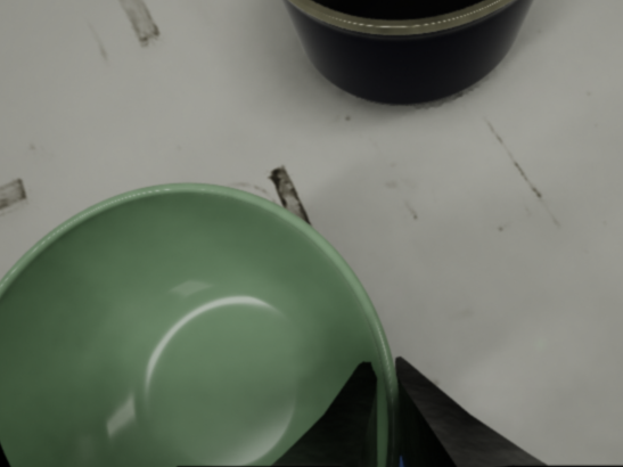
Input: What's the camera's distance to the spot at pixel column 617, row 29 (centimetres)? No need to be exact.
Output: 25 centimetres
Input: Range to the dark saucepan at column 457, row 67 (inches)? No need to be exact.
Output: 9 inches
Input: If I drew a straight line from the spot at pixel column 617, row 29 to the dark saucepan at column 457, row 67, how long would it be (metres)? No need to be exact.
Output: 0.13 metres
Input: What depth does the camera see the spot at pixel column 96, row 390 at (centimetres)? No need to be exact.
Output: 17 centimetres
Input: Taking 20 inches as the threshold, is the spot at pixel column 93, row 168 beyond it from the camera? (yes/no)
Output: no
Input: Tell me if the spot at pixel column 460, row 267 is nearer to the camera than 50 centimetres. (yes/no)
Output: yes
